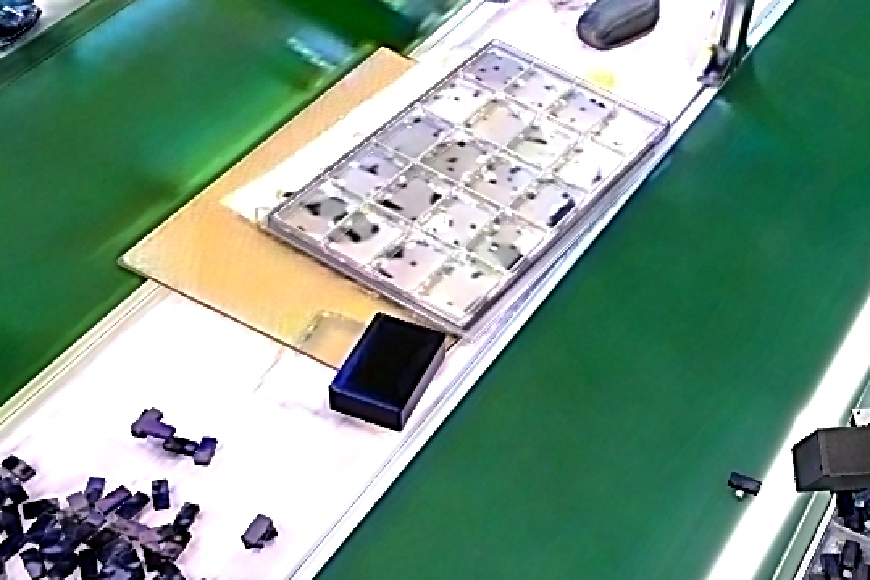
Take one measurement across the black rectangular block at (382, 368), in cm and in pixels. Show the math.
Real span ≈ 8.9 cm
Edges: (351, 350), (424, 392)
Span in the image = √((424 - 351)² + (392 - 350)²) = 84 px
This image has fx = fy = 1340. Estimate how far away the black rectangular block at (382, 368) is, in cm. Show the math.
Distance from the camera = focal length · real span / span in the image = 1340 · 8.9 / 84 = 142.0 cm
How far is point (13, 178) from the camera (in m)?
1.61
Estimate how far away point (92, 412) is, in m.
1.38
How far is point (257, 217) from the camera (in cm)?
159.0
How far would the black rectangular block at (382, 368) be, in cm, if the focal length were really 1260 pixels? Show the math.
Distance from the camera = focal length · real span / span in the image = 1260 · 8.9 / 84 = 133.5 cm
